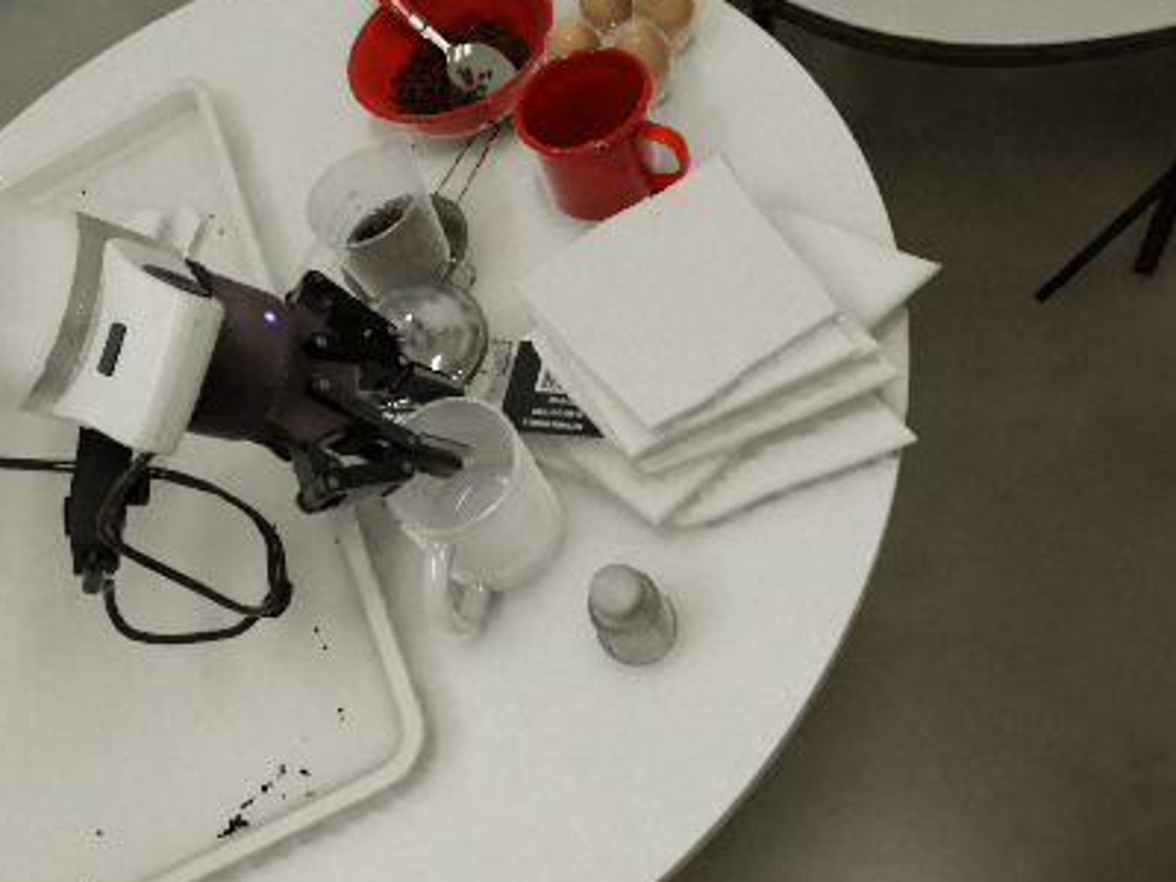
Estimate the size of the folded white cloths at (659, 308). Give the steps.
Real size ≈ 13.4 cm
Opposite edges: (579, 361), (778, 230)
Size in pixels = √((778 - 579)² + (361 - 230)²) = 238 px
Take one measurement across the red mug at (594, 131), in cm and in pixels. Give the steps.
Real size ≈ 7.9 cm
Opposite edges: (537, 161), (649, 103)
Size in pixels = √((649 - 537)² + (161 - 103)²) = 126 px
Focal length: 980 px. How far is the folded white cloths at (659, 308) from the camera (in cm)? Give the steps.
Depth = focal length · real size / size in pixels = 980 · 13.4 / 238 = 55.2 cm
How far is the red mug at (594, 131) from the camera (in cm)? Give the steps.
Depth = focal length · real size / size in pixels = 980 · 7.9 / 126 = 61.4 cm
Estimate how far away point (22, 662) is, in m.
0.66
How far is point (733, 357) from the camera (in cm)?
51.1
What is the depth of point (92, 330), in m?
0.38
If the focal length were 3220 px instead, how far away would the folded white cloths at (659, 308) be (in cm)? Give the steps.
Depth = focal length · real size / size in pixels = 3220 · 13.4 / 238 = 181.3 cm
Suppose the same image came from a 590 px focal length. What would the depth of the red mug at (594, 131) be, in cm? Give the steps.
Depth = focal length · real size / size in pixels = 590 · 7.9 / 126 = 37.0 cm
